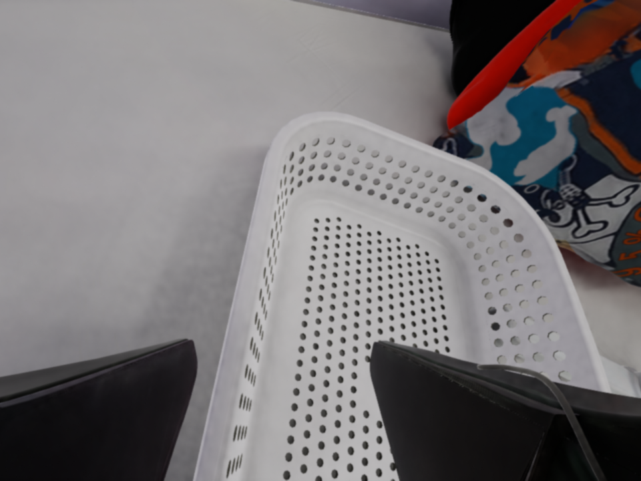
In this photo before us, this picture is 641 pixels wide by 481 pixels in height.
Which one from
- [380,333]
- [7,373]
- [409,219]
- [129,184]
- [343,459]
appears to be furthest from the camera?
[409,219]

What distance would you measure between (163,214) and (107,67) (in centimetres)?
15.9

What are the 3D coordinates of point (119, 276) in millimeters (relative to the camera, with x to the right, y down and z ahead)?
(-139, 25, 228)

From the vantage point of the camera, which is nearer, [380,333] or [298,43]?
[380,333]

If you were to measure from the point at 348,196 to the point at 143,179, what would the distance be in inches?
7.04

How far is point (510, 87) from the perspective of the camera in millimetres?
344

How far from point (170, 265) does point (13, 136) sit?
151 millimetres

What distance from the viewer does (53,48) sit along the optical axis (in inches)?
11.25

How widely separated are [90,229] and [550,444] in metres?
0.273

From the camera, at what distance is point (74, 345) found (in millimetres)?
200

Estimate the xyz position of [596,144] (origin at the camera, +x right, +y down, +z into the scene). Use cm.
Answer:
(22.8, -8.0, 30.4)

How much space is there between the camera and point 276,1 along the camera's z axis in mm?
453

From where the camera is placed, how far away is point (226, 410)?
0.474 ft

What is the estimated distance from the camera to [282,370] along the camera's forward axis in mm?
241

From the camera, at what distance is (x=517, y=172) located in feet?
1.199

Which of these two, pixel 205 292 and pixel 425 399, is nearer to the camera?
pixel 425 399

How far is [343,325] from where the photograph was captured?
0.278m
